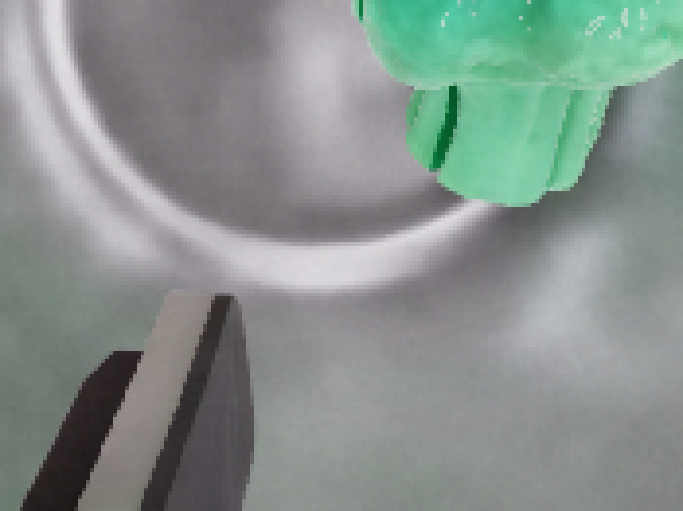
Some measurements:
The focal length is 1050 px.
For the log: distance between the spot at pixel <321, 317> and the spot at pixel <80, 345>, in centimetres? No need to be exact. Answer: approximately 4 centimetres
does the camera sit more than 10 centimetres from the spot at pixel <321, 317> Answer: yep
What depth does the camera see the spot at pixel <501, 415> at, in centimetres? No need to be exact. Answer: approximately 18 centimetres
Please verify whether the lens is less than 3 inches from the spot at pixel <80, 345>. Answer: nope
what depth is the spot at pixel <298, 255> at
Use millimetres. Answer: approximately 187 millimetres
